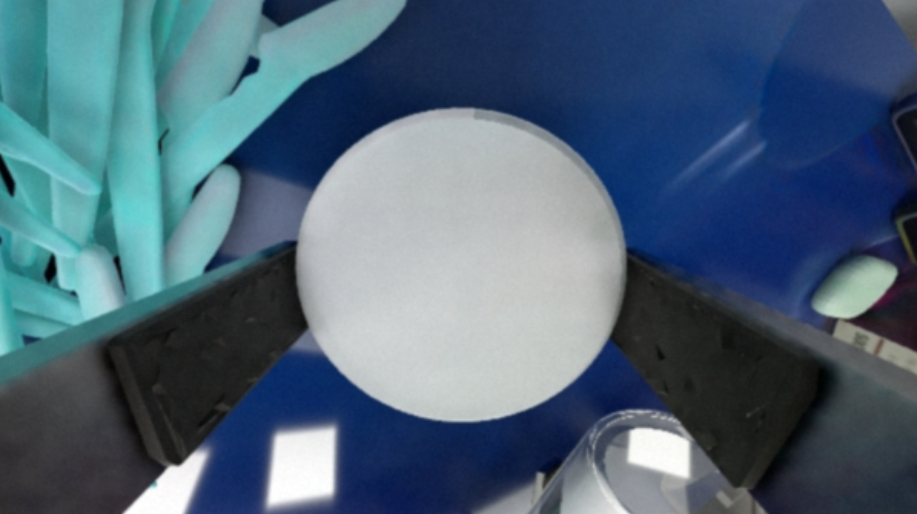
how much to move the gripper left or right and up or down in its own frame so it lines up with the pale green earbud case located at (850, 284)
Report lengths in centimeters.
Right: 25.2 cm, down: 4.1 cm.
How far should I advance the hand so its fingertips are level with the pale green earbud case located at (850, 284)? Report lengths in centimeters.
12.0 cm.
